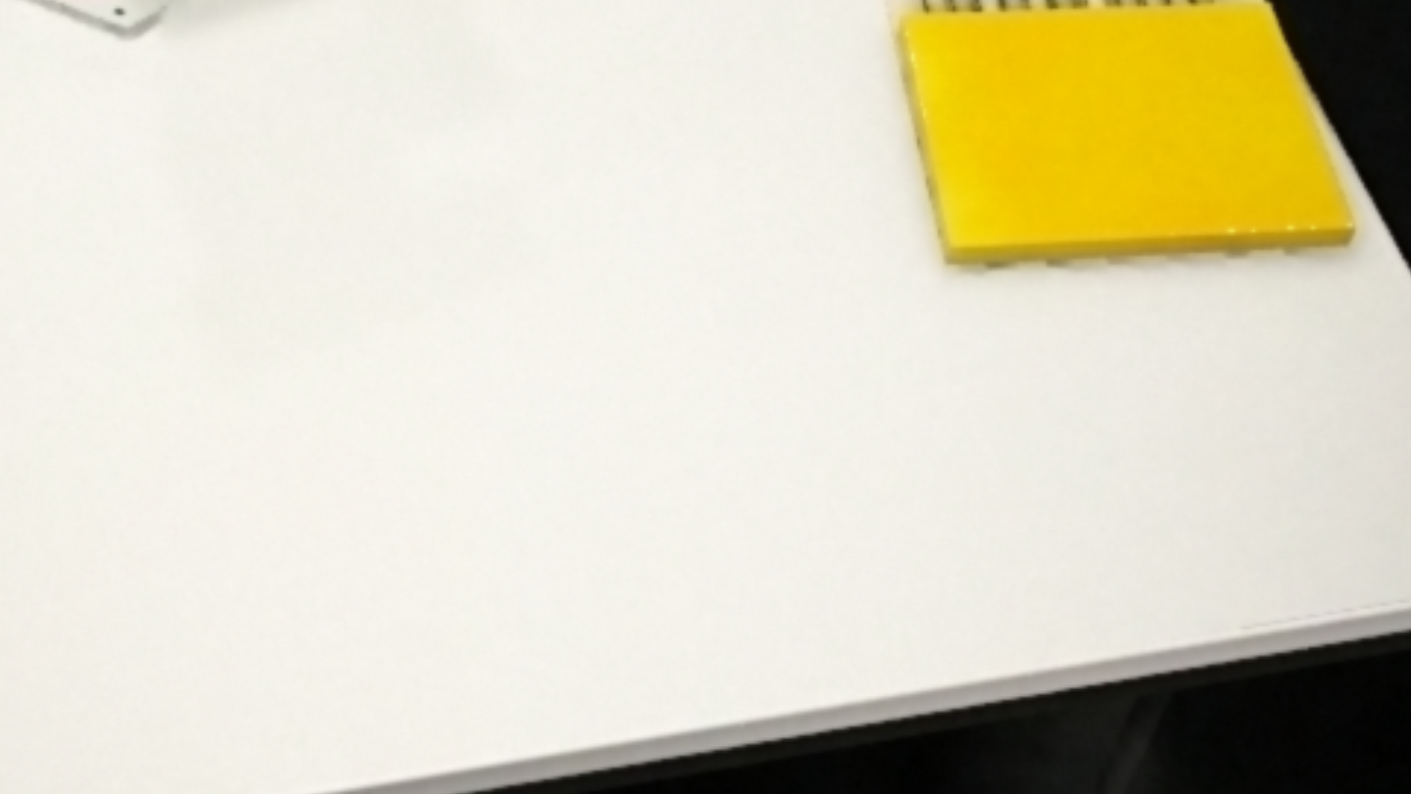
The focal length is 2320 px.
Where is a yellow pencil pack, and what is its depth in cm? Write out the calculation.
Pixel: (1206, 80)
Endpoints: (906, 91), (1272, 6)
Size in pixels = sqrt((1272 - 906)^2 + (91 - 6)^2) = 376 px
Physical size: about 12.5 cm
Distance from the camera = focal length * physical size / size in pixels = 2320 * 12.5 / 376 = 77.1 cm
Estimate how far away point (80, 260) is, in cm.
68.7
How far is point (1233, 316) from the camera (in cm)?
67.8
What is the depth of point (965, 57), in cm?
72.7
